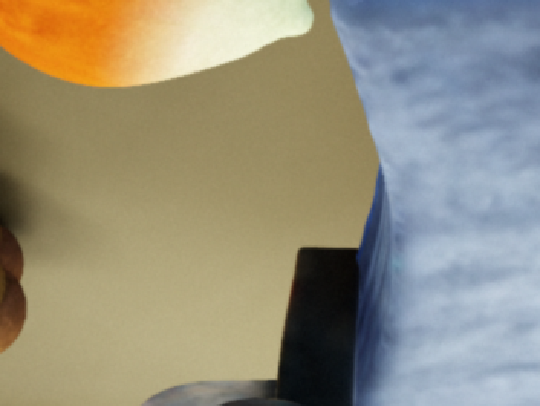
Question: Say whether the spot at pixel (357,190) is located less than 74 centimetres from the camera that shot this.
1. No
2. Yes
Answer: 2. Yes

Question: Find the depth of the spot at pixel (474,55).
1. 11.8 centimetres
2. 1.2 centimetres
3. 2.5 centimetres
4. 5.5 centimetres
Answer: 1. 11.8 centimetres

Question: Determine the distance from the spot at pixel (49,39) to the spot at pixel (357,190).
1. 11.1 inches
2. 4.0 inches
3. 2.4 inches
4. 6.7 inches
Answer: 4. 6.7 inches

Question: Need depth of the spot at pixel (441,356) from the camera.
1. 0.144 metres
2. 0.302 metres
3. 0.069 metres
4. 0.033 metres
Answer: 1. 0.144 metres

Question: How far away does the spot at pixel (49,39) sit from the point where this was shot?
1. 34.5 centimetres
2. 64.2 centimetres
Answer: 1. 34.5 centimetres

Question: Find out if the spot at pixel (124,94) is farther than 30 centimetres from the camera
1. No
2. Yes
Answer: 2. Yes

